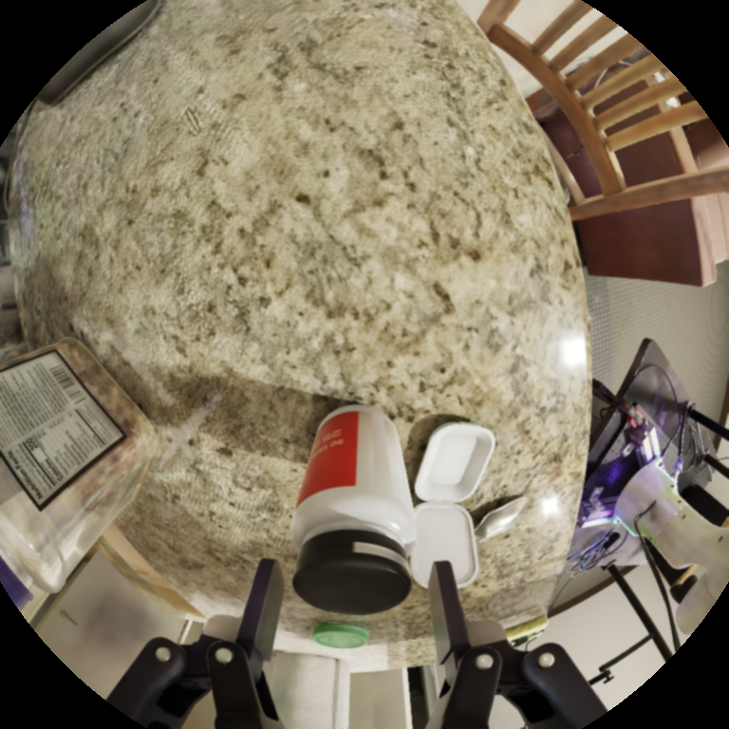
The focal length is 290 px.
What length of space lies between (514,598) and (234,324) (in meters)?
0.420

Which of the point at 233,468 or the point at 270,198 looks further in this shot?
the point at 233,468

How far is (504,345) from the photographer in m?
0.160

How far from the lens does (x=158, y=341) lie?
159 millimetres

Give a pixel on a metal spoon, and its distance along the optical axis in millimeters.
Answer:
(495, 517), 186 millimeters

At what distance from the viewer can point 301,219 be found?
141mm

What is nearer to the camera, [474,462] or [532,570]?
[474,462]

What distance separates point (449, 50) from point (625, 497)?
756mm

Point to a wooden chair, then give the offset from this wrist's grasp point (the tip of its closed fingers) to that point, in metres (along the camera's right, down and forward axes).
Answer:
(608, 177), offset (0.463, -0.433, 0.234)

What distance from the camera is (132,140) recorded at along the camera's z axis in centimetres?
11.7

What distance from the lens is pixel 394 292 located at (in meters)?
0.152

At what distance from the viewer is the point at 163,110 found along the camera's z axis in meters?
0.113

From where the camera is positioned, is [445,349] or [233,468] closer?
[445,349]

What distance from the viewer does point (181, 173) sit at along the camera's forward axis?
0.424ft

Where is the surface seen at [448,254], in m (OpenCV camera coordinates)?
(0.045, -0.059, 0.146)

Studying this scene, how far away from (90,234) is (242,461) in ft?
0.690

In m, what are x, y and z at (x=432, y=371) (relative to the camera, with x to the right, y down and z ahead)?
(0.039, 0.004, 0.165)

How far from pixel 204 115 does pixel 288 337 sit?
16.1cm

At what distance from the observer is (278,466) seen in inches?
7.21
